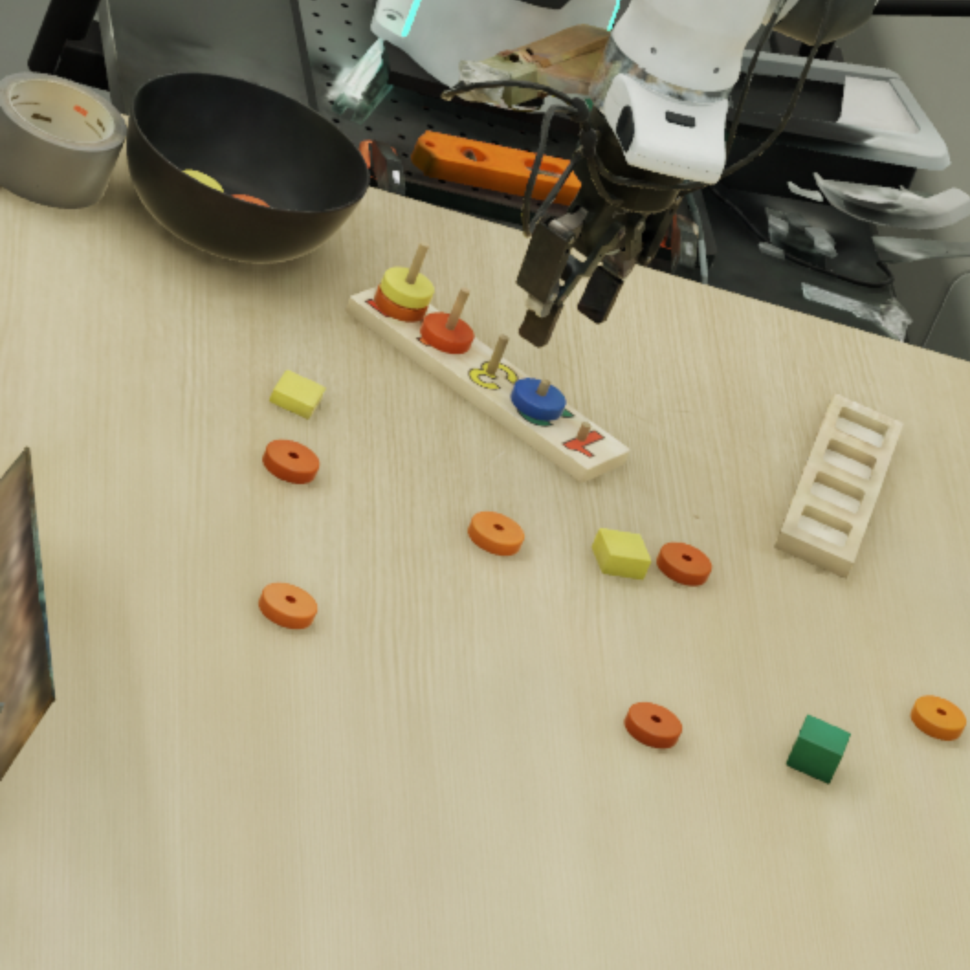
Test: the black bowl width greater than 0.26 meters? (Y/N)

N

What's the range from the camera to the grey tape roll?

Around 4.50 meters

